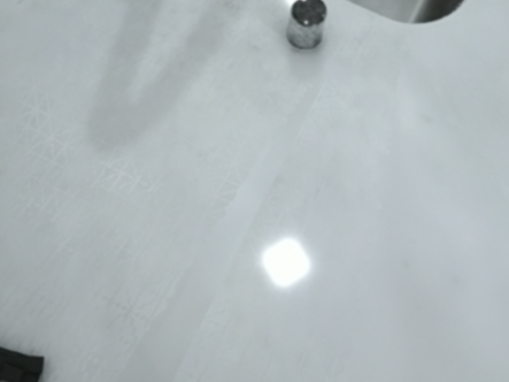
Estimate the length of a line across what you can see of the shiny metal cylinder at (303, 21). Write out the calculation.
Real size ≈ 4.3 cm
Edges: (288, 19), (324, 25)
Size in the image = √((324 − 288)² + (25 − 19)²) = 36 px
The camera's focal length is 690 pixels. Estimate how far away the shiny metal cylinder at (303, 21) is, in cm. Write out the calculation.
Depth = focal length × real size ÷ size in the image = 690 × 4.3 ÷ 36 = 82.4 cm
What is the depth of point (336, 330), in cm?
74.1
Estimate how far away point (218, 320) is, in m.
0.742
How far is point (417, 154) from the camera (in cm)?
80.8
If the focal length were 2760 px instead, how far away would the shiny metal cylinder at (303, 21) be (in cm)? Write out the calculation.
Depth = focal length × real size ÷ size in the image = 2760 × 4.3 ÷ 36 = 329.7 cm
